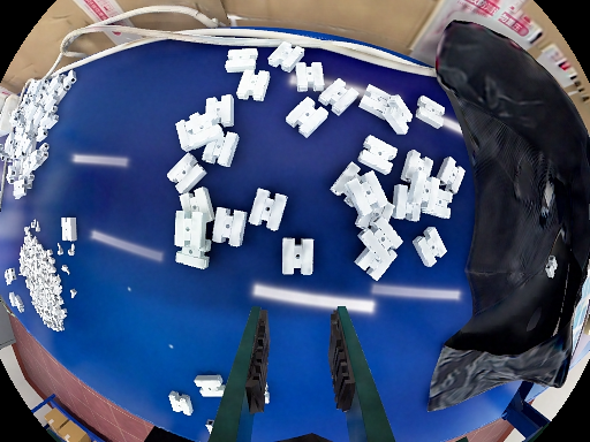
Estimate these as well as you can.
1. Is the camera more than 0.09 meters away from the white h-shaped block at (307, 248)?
Yes
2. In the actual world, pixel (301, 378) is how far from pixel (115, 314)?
0.159 meters
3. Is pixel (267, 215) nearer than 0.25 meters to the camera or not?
Yes
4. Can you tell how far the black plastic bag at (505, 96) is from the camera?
0.104 meters
